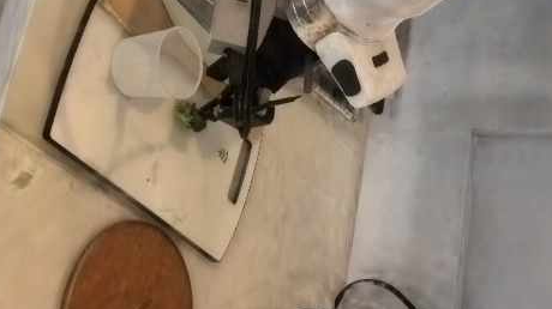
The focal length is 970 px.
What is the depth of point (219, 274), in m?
1.06
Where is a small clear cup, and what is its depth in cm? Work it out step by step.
Position in the image: (166, 53)
Edges: (110, 62), (202, 62)
Apparent size = 202 − 110 = 92 px
Physical size ≈ 8.8 cm
Distance = focal length × physical size ÷ apparent size = 970 × 8.8 ÷ 92 = 92.8 cm
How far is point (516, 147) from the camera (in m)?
1.26
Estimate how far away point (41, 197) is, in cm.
85.7
